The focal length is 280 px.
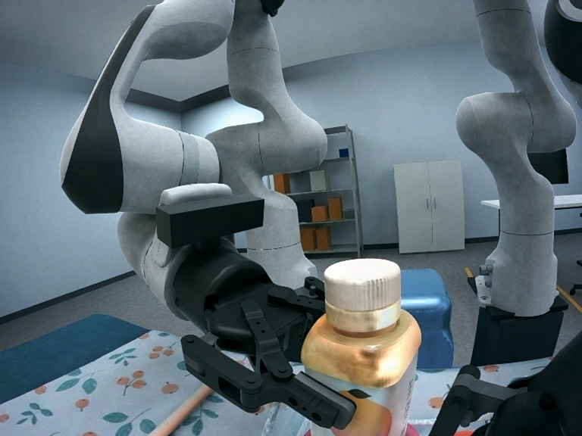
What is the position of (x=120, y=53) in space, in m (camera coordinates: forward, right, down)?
(0.206, -0.170, -0.165)

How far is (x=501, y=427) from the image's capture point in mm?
68

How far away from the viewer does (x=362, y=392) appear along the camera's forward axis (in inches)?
4.50

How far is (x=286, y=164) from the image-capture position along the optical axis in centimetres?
50.8

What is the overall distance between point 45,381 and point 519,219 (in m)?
0.83

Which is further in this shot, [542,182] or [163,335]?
[163,335]

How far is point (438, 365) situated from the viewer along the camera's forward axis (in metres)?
0.42

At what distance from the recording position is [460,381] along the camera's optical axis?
0.09 metres

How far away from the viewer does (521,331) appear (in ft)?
1.10

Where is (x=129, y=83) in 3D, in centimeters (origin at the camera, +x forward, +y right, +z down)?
(22.2, -16.1, -13.4)

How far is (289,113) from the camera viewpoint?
483 millimetres

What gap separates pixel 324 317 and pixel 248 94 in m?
0.44

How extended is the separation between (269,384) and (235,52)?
20.85 inches

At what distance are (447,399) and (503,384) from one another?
10.19 inches

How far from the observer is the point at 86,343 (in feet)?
1.35

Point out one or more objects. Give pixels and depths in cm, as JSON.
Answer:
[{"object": "wooden stick", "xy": [171, 423], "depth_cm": 22.7}]

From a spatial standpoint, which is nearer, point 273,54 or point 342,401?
point 342,401
